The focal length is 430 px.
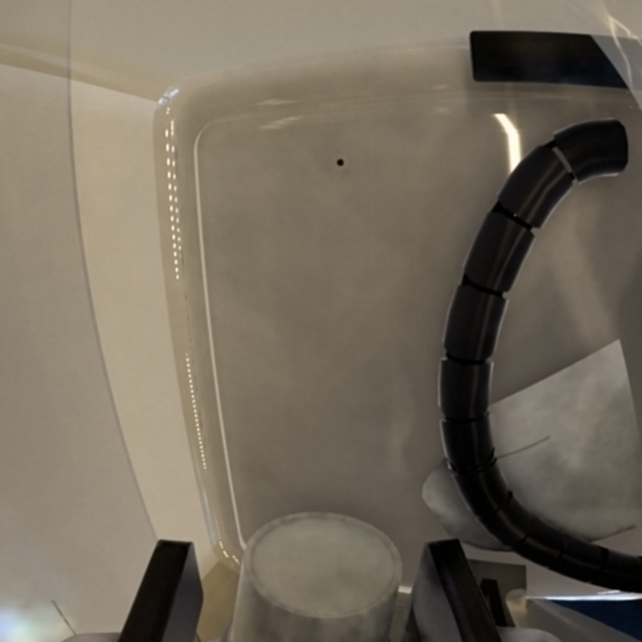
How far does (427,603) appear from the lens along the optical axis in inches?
2.91

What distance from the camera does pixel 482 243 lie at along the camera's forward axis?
0.233ft

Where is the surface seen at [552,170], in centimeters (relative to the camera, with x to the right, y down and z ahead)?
(4.0, -2.4, 6.3)

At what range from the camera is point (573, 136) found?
0.061 m

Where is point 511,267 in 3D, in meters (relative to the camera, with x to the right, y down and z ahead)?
(0.033, -0.009, 0.070)

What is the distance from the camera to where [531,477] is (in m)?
0.087

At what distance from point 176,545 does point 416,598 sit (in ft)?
0.173

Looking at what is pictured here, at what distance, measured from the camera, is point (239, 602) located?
0.088 m

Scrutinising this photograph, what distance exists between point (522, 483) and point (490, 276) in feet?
0.170

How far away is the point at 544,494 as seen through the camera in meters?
0.088

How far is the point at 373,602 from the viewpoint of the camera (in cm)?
7.8

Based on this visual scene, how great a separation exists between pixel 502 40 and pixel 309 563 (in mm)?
112

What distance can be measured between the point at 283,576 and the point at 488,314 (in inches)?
2.74

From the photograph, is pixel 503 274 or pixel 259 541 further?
pixel 259 541

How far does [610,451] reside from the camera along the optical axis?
7.8 centimetres

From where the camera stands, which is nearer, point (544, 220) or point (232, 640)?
point (544, 220)
